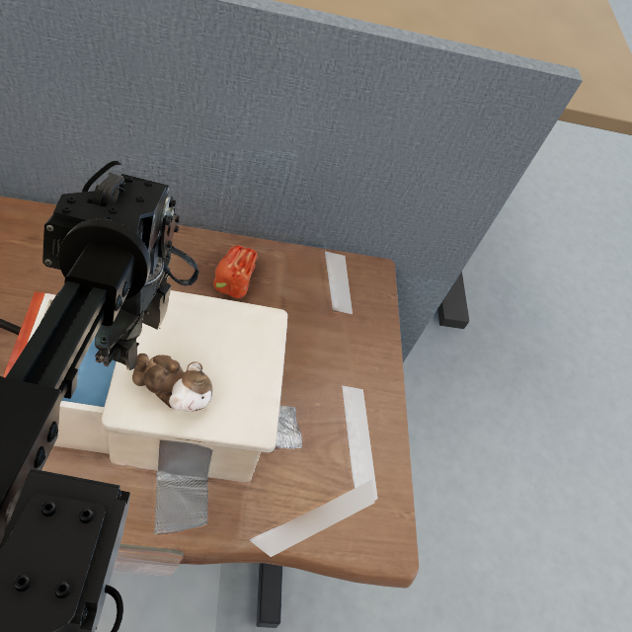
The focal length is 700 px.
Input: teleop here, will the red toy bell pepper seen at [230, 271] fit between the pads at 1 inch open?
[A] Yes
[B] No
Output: B
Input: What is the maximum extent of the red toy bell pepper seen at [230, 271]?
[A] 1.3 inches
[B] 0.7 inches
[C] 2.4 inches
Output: C
